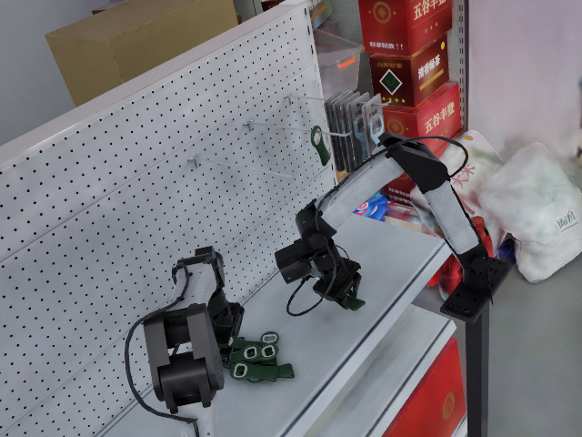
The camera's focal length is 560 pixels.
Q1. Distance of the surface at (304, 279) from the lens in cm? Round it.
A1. 128

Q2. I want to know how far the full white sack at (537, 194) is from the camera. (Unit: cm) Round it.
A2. 252

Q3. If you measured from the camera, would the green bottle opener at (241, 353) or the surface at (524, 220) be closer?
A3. green bottle opener at (241, 353)

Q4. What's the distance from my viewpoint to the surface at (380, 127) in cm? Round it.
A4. 128

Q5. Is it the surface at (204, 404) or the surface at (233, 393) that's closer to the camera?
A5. surface at (204, 404)

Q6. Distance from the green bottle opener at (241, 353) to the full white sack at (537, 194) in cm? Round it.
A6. 179

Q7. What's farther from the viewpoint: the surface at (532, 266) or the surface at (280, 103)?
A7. surface at (532, 266)

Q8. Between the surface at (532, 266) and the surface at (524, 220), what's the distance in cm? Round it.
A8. 21

